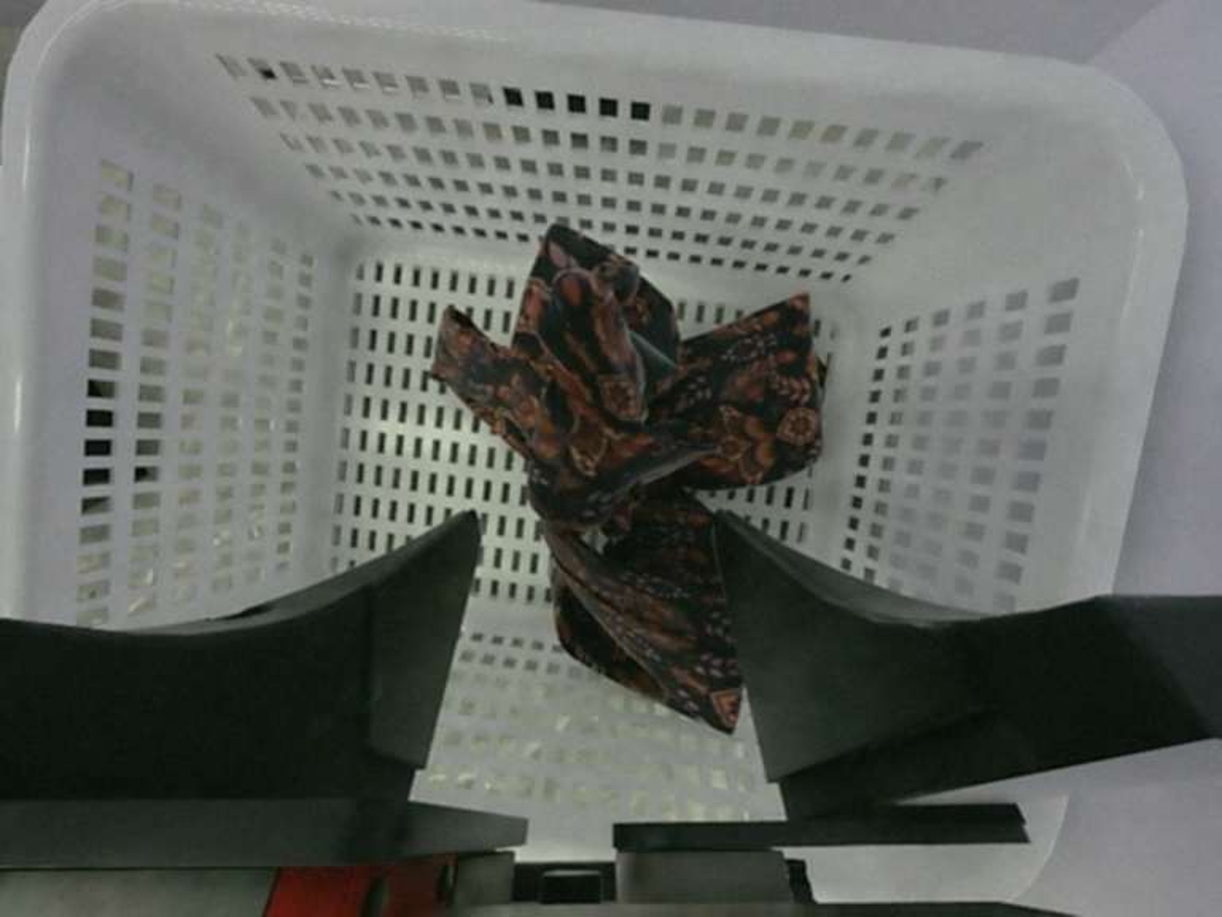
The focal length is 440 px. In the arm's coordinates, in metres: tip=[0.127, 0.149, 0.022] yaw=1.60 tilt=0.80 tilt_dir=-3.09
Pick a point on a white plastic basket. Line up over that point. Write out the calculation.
White plastic basket: pixel (1113, 230)
Where the gripper would land: (601, 485)
Offset right in the image ≈ 0.157 m
Offset up in the image ≈ 0.080 m
Image right, in the arm's axes = (cos(yaw), sin(yaw)) = (cos(1.60), sin(1.60)) = (-0.029, 1.000)
Image up, in the arm's axes = (-sin(yaw), cos(yaw)) = (-1.000, -0.029)
Move = offset right × image right + offset up × image up = 0.157 × (-0.029, 1.000) + 0.080 × (-1.000, -0.029) = (-0.085, 0.155) m
Goal = tip + move = (0.127, 0.149) + (-0.085, 0.155) = (0.042, 0.304) m
Distance to move = √((-0.085)² + 0.155²) = 0.177 m
Lined up to begin with (within 0.02 m)? 0.177 ≥ 0.02, so no
